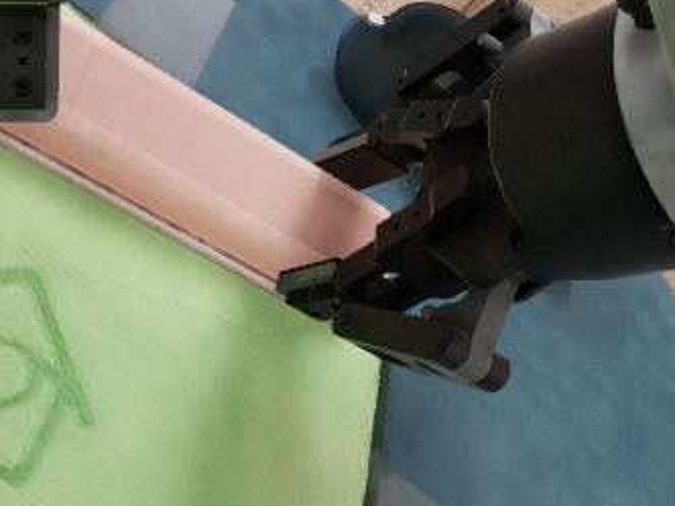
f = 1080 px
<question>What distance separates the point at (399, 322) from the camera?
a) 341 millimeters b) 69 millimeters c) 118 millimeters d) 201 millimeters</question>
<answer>a</answer>
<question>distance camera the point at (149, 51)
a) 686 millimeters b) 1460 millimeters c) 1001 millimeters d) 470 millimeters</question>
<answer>d</answer>
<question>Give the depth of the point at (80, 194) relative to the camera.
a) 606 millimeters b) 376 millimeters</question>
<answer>b</answer>
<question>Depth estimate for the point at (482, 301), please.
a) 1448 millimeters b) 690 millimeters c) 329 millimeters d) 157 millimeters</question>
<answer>c</answer>
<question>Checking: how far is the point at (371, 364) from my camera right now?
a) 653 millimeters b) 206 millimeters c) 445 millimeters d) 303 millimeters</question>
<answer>c</answer>
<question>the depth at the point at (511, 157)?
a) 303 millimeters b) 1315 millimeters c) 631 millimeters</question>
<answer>a</answer>
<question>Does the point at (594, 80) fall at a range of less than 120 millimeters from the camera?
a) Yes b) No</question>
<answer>b</answer>
